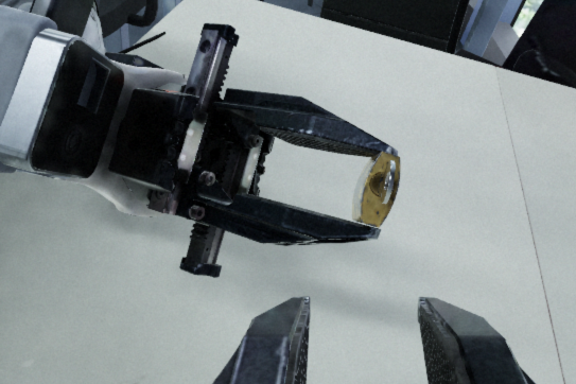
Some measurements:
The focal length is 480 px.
1. What direction, left or right, puts the gripper in line with point (407,186)?
Right.
2. How far apart are the fingertips and the brass padlock at pixel (373,181)? Round it.
About 6 cm.
3. Tell me whether point (83,309) is left or right of the end effector.
Left.
4. tcp to point (83,309) along the approach axis, how far
Round it.
About 15 cm.
5. Tell me how much farther the gripper must advance to line up with point (407,186). Round it.
About 30 cm.
6. What's the vertical misalignment between the gripper heading and point (83,309), seen in the wrist cam? Round it.
10 cm down.
